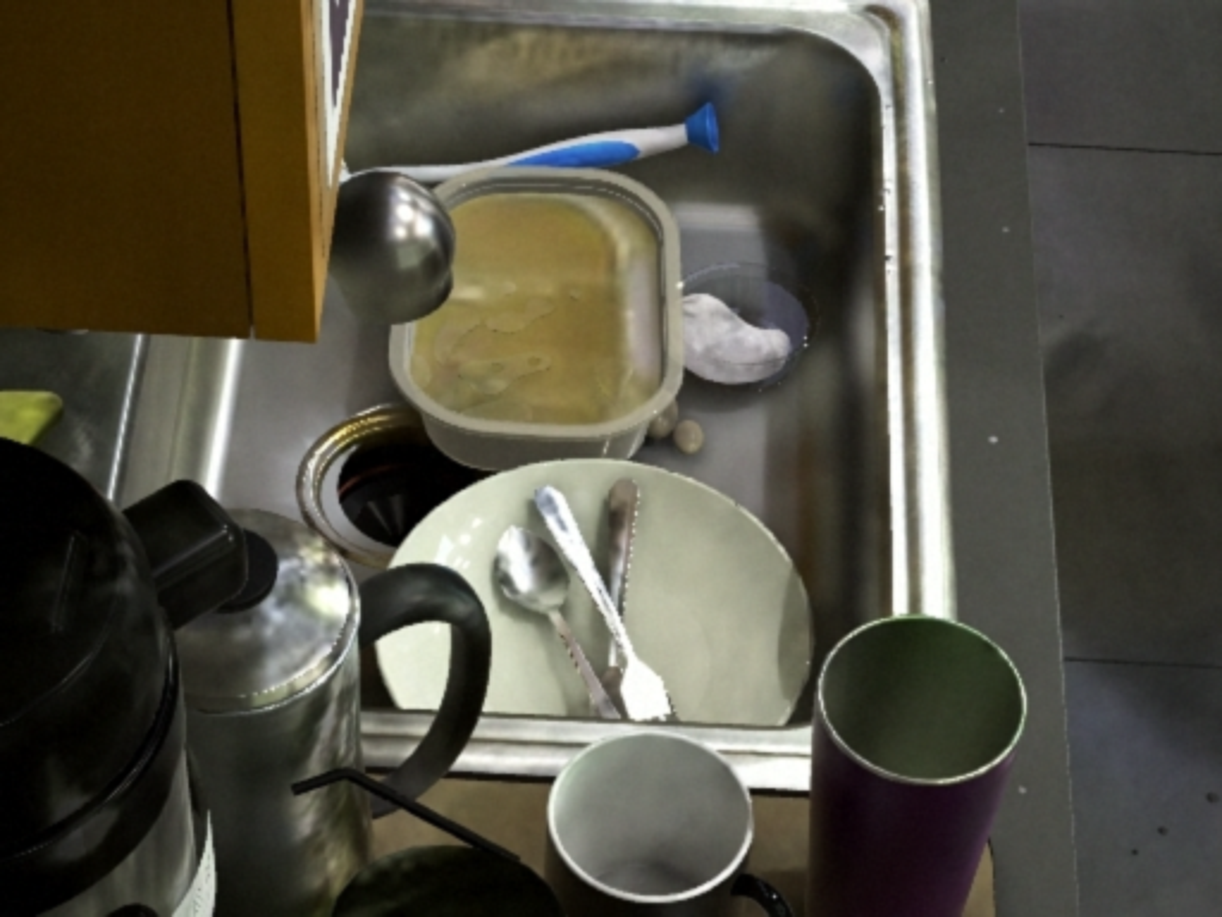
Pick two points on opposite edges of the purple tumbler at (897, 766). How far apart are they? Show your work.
Real size ≈ 7.9 cm
Opposite edges: (811, 763), (1011, 770)
Apparent size = √((1011 - 811)² + (770 - 763)²) = 200 px
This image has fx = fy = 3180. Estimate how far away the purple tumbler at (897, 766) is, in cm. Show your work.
Depth = focal length × real size / apparent size = 3180 × 7.9 / 200 = 125.6 cm
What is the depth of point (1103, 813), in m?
2.455
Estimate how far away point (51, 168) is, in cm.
88.7
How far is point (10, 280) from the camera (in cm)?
92.1
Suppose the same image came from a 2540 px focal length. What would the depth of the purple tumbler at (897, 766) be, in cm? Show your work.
Depth = focal length × real size / apparent size = 2540 × 7.9 / 200 = 100.3 cm
